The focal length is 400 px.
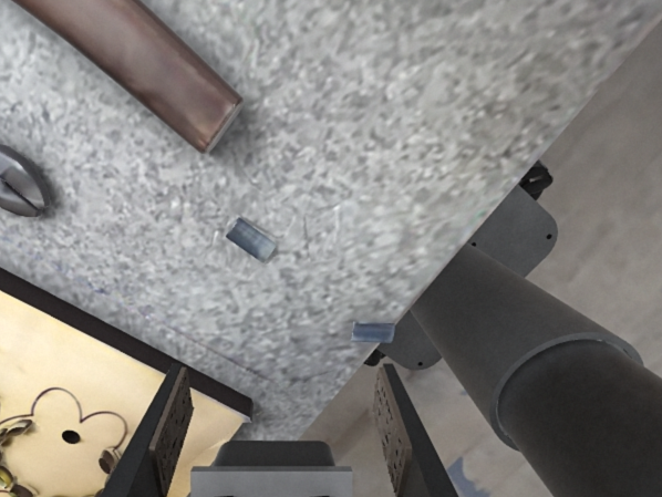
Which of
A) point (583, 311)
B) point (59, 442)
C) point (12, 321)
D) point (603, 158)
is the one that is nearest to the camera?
point (12, 321)

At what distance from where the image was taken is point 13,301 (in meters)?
0.181

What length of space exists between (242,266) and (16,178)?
111mm

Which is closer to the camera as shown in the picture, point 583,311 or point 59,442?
point 59,442

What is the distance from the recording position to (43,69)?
0.580 ft

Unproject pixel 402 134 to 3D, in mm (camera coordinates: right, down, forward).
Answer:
(31, -50, 204)

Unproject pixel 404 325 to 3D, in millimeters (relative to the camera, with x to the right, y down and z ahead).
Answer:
(176, 208, 1006)

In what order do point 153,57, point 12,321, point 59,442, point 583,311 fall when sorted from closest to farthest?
point 153,57
point 12,321
point 59,442
point 583,311

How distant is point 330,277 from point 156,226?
0.094m

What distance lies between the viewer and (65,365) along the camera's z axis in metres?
0.193

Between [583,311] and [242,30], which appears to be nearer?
[242,30]

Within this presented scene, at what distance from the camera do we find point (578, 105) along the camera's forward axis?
0.211 m

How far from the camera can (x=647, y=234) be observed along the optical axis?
1.351 m

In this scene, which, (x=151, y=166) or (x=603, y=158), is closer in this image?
(x=151, y=166)

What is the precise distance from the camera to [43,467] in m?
0.208

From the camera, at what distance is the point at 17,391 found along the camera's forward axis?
0.194m

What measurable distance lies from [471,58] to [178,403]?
192 mm

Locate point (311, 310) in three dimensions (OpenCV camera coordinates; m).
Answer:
(-0.013, 0.038, 0.222)

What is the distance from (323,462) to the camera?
2.67 inches

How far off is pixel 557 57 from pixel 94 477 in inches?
13.05

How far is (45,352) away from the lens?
0.623 ft

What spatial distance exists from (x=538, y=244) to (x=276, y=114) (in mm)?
938

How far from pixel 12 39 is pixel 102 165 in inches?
2.26
